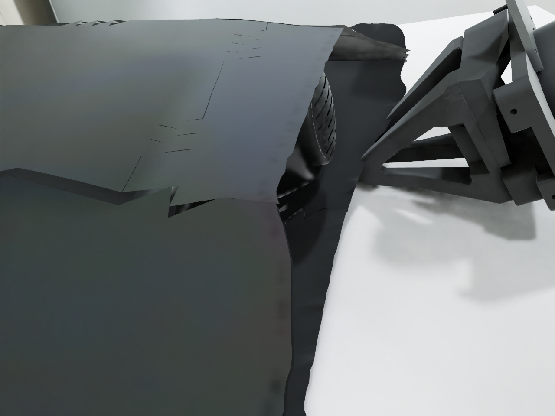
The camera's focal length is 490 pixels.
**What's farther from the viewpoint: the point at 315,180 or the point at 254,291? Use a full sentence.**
Of the point at 315,180 and the point at 254,291, the more remote from the camera is the point at 315,180.

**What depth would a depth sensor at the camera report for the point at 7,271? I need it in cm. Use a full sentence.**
The estimated depth of the point at 7,271 from the camera is 11.5 centimeters.

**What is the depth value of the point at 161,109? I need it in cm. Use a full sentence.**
Along the camera's viewing axis, the point at 161,109 is 15.1 centimeters out.

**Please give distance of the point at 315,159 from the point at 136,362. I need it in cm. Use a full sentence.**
As the crow flies, the point at 315,159 to the point at 136,362 is 14.5 centimeters.

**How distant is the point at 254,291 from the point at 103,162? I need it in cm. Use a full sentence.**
The point at 103,162 and the point at 254,291 are 5.6 centimeters apart.

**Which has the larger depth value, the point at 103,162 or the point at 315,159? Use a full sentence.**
When the point at 103,162 and the point at 315,159 are compared by camera distance, the farther is the point at 315,159.

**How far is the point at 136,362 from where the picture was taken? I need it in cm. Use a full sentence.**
In camera coordinates, the point at 136,362 has a depth of 10.2 centimeters.

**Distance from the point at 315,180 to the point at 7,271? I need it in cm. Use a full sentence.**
The distance of the point at 7,271 from the point at 315,180 is about 18.6 centimeters.

